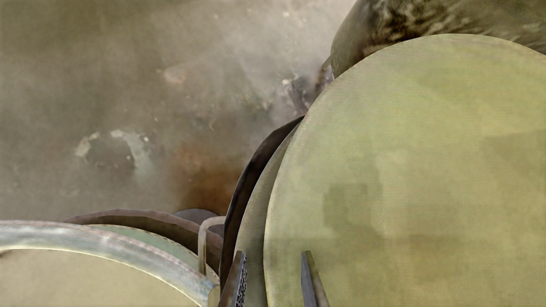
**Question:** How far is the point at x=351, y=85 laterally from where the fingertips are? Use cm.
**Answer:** Just about 6.6 cm right.

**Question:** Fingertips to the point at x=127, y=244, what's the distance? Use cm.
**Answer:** Looks like 16.4 cm.

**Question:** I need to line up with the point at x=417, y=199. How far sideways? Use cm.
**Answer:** From here, 11.2 cm right.

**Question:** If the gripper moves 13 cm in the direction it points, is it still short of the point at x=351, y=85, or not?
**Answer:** no

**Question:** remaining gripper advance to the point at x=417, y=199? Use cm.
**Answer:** Approximately 2.6 cm.

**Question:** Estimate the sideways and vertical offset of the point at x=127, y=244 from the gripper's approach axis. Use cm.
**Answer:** Go 14.8 cm left and 2.6 cm down.

